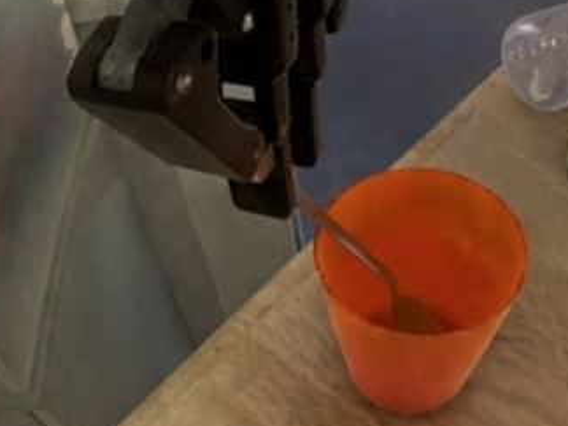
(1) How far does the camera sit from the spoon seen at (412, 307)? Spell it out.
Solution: Two hundred sixty-six millimetres.
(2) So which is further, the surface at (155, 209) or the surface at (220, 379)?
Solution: The surface at (155, 209).
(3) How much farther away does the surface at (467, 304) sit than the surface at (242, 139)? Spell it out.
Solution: One hundred twelve millimetres.
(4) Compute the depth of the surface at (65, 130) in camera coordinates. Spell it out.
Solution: Four hundred eighty-eight millimetres.
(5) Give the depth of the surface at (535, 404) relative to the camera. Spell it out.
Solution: Two hundred sixty-four millimetres.
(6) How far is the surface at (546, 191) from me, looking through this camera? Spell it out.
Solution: Three hundred forty-six millimetres.
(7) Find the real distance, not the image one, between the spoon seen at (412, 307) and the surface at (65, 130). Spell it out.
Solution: Three hundred thirty-three millimetres.
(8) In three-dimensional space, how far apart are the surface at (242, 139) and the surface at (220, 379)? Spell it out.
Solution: One hundred fifty-nine millimetres.
